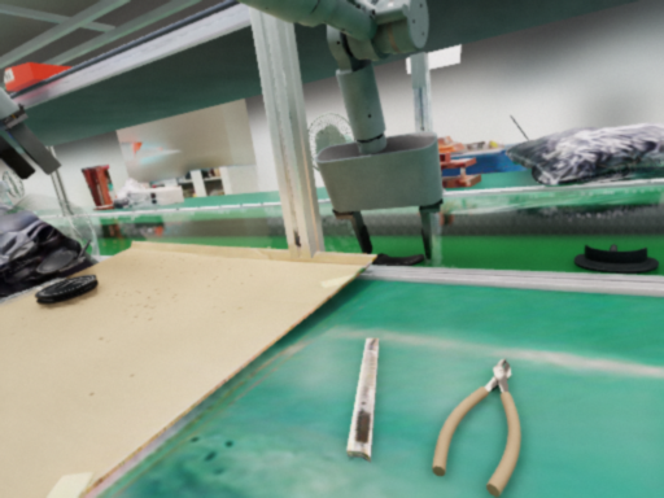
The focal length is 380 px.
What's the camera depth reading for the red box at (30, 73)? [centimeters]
~80.6cm.
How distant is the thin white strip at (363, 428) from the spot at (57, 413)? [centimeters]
~24.7cm.
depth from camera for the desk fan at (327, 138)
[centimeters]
~146.2cm.
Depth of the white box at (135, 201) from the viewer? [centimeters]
~204.3cm.
